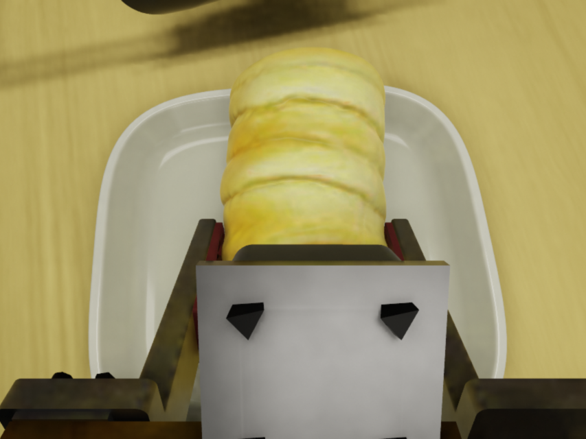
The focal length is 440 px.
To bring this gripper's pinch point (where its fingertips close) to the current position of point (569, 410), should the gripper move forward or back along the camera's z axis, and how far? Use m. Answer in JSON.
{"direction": "back", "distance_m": 0.071}

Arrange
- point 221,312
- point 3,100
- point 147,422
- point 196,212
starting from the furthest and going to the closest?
point 3,100 → point 196,212 → point 147,422 → point 221,312

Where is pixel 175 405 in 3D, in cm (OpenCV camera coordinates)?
(-2.5, 3.9, 9.3)

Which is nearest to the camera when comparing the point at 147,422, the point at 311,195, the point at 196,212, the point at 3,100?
the point at 147,422

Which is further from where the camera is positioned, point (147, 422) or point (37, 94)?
point (37, 94)

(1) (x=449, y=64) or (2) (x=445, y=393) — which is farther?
(1) (x=449, y=64)

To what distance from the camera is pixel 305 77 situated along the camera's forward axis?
5.33 inches

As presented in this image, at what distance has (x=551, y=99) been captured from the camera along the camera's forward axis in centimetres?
20.2

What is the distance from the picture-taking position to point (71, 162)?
0.19 metres

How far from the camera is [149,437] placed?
71 millimetres

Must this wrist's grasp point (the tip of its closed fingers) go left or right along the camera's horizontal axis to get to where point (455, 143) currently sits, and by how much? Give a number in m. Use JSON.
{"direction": "right", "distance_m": 0.063}

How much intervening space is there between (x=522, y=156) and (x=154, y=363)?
0.17 meters

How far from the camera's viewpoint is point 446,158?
181 millimetres

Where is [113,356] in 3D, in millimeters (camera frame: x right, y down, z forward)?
(-63, 48, 156)

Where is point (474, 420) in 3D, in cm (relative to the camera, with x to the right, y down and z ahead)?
(3.1, 3.5, 7.6)

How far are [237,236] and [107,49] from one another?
14.0cm

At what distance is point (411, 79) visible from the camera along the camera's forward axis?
0.674ft

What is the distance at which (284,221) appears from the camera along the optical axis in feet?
0.41

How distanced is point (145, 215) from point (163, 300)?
36mm

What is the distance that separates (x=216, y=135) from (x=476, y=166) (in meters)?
0.11

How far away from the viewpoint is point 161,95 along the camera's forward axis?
0.666ft

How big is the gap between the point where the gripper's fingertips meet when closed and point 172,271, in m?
0.06

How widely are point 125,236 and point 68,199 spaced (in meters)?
0.04

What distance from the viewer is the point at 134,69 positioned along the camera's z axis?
0.21 metres

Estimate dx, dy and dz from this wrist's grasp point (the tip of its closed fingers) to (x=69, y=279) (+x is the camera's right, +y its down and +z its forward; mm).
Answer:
(-92, 16, 31)

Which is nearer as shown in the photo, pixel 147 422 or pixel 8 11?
pixel 147 422
